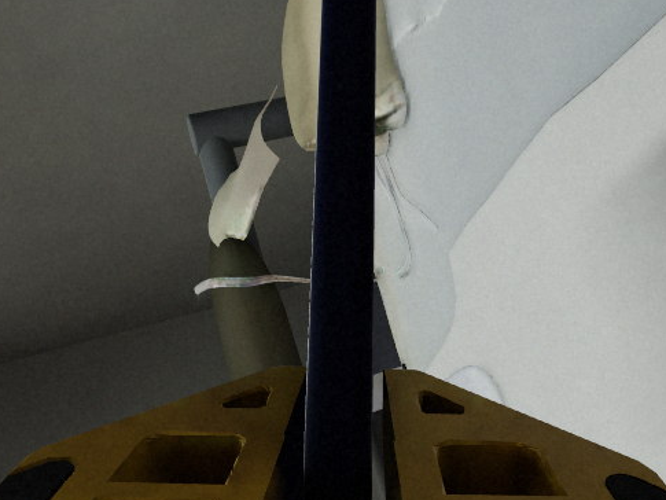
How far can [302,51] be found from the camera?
656 millimetres

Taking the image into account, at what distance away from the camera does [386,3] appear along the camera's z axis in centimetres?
57.0

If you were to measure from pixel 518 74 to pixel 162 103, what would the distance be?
1426mm

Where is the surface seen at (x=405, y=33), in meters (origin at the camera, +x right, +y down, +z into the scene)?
(0.057, -0.169, 0.549)

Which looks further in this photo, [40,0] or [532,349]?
[40,0]

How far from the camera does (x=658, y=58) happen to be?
300mm

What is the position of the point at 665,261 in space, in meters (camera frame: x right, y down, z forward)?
(0.157, 0.006, 0.325)

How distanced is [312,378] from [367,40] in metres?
0.041

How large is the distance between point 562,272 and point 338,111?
0.357 meters

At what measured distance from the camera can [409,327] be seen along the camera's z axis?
70.5 cm

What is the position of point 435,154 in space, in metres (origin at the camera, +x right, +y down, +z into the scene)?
(0.081, -0.075, 0.549)

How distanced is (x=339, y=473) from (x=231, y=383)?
25 millimetres

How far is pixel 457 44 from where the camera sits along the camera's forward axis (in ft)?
1.557

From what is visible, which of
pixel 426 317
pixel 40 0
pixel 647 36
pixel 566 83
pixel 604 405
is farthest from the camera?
pixel 40 0

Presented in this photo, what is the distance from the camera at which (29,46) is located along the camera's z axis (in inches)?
54.63

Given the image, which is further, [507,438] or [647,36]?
[647,36]

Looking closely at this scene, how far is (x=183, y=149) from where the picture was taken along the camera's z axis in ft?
6.420

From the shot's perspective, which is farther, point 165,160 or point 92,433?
point 165,160

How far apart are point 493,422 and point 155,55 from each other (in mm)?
1575

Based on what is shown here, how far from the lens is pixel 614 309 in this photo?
0.370 meters

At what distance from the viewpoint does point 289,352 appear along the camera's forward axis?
2.453 feet

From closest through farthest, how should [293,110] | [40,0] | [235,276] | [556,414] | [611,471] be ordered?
[611,471]
[556,414]
[293,110]
[235,276]
[40,0]
